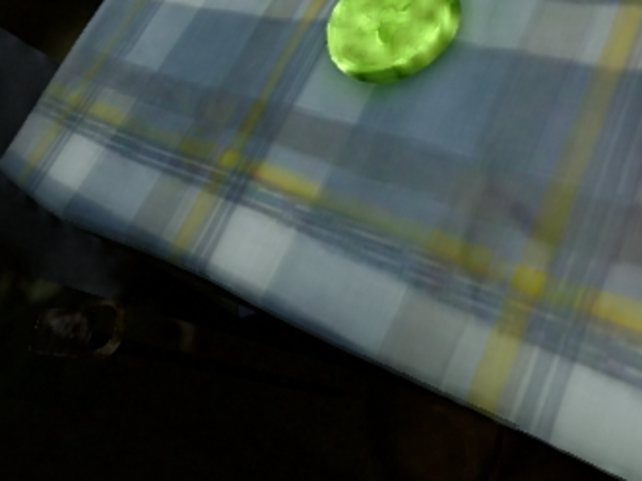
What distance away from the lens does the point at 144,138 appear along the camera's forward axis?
0.749 feet

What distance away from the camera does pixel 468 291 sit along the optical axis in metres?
0.13

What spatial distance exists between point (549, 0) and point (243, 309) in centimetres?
34.4

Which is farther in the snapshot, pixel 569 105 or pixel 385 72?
pixel 385 72

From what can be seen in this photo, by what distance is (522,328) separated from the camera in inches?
4.75

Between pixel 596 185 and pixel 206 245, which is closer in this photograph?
pixel 596 185

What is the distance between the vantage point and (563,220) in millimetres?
123

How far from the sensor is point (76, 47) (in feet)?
0.94

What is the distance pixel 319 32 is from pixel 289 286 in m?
0.09

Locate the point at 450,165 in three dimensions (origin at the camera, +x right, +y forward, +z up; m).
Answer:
(0.034, 0.145, 0.019)

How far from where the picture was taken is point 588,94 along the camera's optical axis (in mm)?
128

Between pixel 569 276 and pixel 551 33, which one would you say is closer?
pixel 569 276

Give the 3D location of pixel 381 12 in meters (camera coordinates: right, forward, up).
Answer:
(0.019, 0.172, 0.072)

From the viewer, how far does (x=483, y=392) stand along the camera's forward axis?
0.12 metres

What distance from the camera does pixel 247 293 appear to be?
171mm

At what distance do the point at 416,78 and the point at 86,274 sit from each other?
39.8 cm

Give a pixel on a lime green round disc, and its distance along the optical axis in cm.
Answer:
(373,32), 17.1 cm

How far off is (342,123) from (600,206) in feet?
0.27
